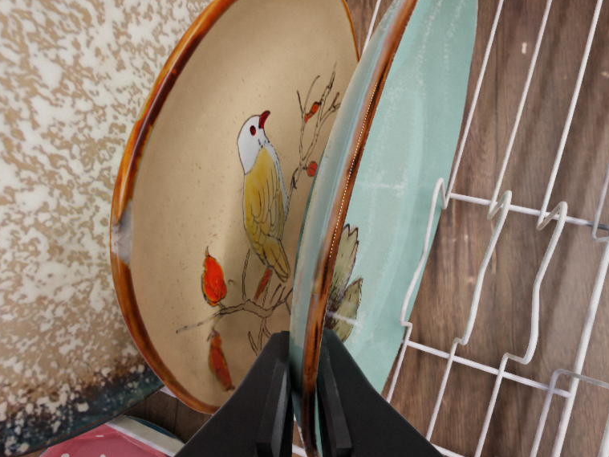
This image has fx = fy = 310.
Pixel (578, 298) has a depth from the camera of 221 mm.
The depth of pixel (190, 346) is 116 mm.
For pixel (378, 306) versus pixel (424, 83), the deeper object is pixel (378, 306).
From where the picture was taken, pixel (22, 236) is about 120 mm away.
The real-world distance between pixel (424, 83) and pixel (452, 17) is approximately 26 mm.
Pixel (312, 97) has a depth from the camera of 177 mm.
From the lens, pixel (452, 17) is about 133 mm away.
A straight line from pixel (578, 298) to pixel (22, 236) would be 324 mm long.
